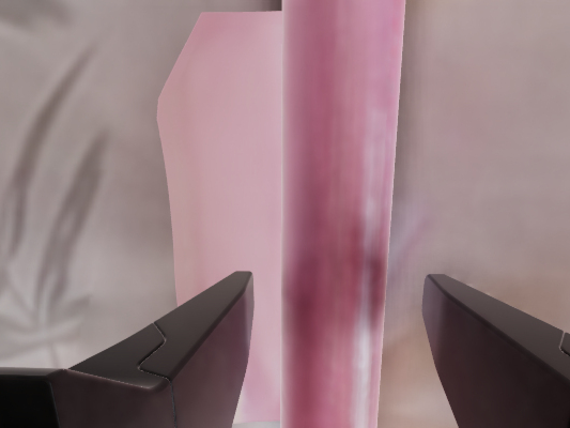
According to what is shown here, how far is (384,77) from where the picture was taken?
0.088m

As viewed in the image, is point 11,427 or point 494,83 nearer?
point 11,427

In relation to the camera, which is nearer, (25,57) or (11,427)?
(11,427)

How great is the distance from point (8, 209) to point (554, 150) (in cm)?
13.9

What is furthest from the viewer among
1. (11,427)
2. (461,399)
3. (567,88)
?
(567,88)

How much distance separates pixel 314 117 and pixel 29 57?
73mm

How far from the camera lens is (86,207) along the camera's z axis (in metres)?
0.119

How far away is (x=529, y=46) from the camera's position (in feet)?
0.344

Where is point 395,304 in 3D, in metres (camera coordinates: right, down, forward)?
(0.030, 0.024, 0.124)

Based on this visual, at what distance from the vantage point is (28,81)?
0.111m

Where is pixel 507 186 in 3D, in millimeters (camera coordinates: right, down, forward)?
(55, -7, 114)

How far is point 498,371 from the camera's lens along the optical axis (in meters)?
0.072

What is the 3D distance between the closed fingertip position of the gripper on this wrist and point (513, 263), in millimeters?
48

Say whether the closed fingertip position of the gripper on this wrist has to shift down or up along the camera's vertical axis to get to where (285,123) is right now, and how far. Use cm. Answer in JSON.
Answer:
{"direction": "up", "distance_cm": 3.8}

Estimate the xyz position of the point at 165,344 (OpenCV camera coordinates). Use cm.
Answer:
(-1.8, 1.9, 6.7)

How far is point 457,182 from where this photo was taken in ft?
0.373

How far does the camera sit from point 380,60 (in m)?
0.086

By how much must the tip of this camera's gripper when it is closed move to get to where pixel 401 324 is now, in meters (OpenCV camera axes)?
(0.019, 0.011, 0.016)

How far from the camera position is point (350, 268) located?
0.312 ft

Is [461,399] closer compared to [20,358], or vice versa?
[461,399]

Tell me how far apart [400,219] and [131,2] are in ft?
0.273

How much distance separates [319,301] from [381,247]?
1.7 cm

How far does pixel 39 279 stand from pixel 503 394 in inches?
4.57

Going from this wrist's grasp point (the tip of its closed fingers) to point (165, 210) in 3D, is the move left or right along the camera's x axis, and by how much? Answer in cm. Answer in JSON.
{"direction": "left", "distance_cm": 4.4}

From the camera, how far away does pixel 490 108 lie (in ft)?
0.357

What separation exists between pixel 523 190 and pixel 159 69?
93 mm

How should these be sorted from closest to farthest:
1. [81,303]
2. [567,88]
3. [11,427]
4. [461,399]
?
[11,427]
[461,399]
[567,88]
[81,303]
